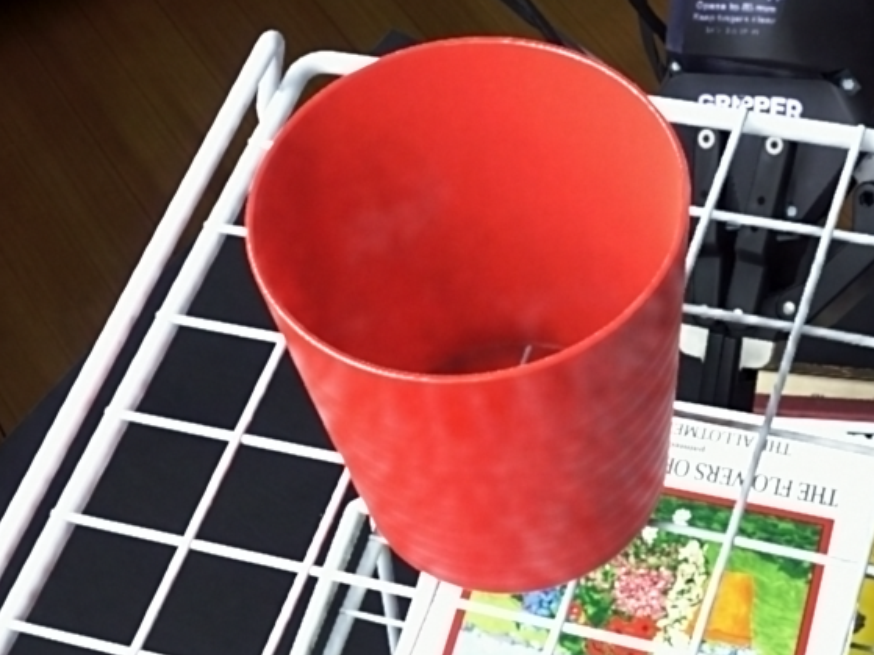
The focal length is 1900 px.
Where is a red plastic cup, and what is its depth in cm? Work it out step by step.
Position in the image: (504, 241)
Edges: (393, 53), (626, 546)
Size in the image = √((626 - 393)² + (546 - 53)²) = 545 px
True size ≈ 10.2 cm
Depth = focal length × true size / size in the image = 1900 × 10.2 / 545 = 35.6 cm
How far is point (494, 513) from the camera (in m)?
0.344
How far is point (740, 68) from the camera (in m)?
0.624
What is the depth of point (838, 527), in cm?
58.7
